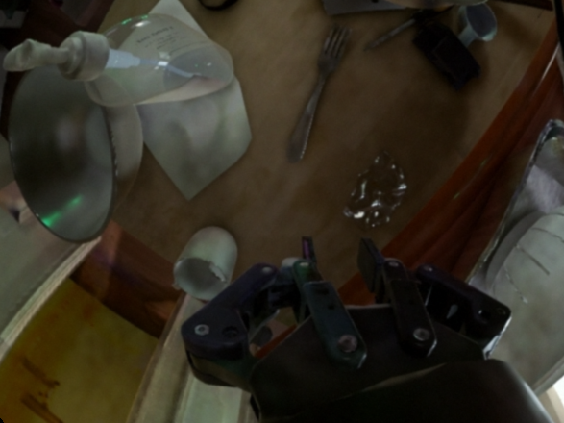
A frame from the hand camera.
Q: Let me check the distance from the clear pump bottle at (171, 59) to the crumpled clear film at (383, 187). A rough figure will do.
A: In the real scene, the clear pump bottle at (171, 59) and the crumpled clear film at (383, 187) are separated by 12 inches, point to point.
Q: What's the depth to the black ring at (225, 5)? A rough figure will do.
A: The distance between the camera and the black ring at (225, 5) comes out to 9 inches.
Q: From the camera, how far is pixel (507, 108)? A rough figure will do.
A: Looking through the camera, pixel (507, 108) is about 7 inches away.
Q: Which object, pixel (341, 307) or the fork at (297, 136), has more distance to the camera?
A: Of pixel (341, 307) and the fork at (297, 136), the one with the larger depth is the fork at (297, 136).
